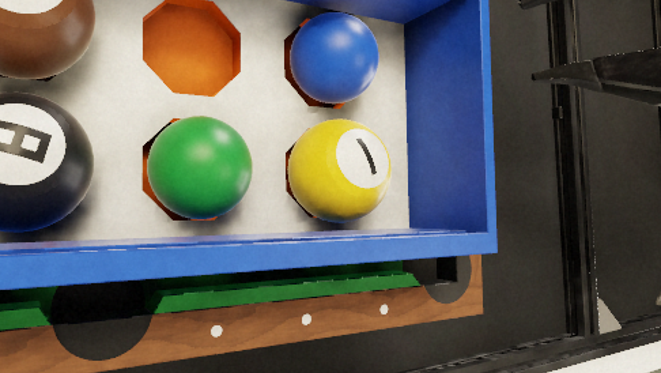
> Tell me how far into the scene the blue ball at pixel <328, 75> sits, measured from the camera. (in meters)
0.160 m
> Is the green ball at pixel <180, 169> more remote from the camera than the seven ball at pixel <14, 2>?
yes
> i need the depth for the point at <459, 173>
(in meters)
0.172 m
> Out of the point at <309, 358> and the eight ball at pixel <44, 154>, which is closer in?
the eight ball at pixel <44, 154>
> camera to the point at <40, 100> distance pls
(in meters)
0.117 m
